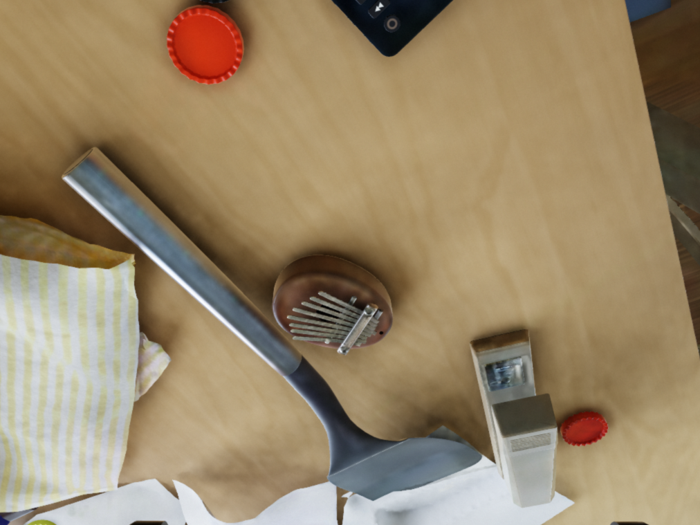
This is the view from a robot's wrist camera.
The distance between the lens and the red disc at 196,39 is 249 mm.
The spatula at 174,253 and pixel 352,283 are 93 mm apart.
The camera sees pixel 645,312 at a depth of 358 mm.
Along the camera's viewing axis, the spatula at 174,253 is 293 mm out.
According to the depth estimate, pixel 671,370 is 390 mm from the camera.
